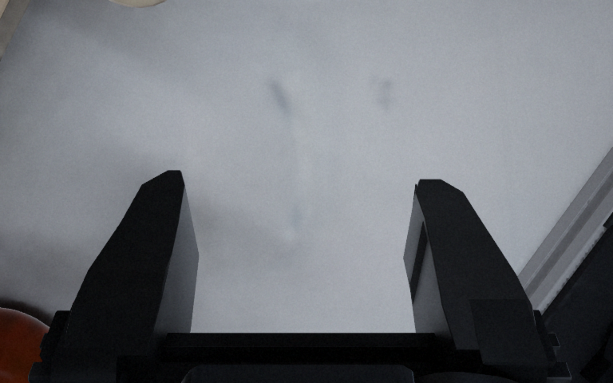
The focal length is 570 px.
the surface at (464, 313) distance from lens (mm): 103
lens-to-surface at (329, 307) distance (mm): 243
camera-to-surface at (178, 191) distance (mm): 127
range to the surface at (306, 171) (mm): 211
